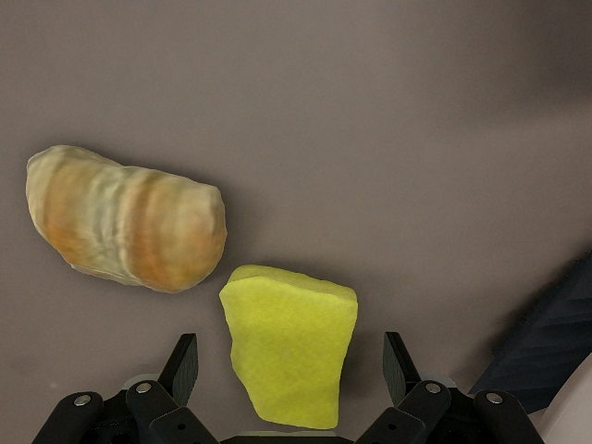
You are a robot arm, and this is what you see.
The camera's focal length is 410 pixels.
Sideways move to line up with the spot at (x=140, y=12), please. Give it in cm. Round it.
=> 6cm left.
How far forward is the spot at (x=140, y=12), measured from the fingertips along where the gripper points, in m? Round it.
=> 0.01m.
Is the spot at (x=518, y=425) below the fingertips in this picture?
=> Yes.
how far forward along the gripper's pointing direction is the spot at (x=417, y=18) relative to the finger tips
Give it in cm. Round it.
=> 1cm.
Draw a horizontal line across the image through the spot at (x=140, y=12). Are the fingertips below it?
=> Yes.
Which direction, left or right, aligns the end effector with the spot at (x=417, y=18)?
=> Right.
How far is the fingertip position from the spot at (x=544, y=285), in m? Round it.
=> 0.13m.
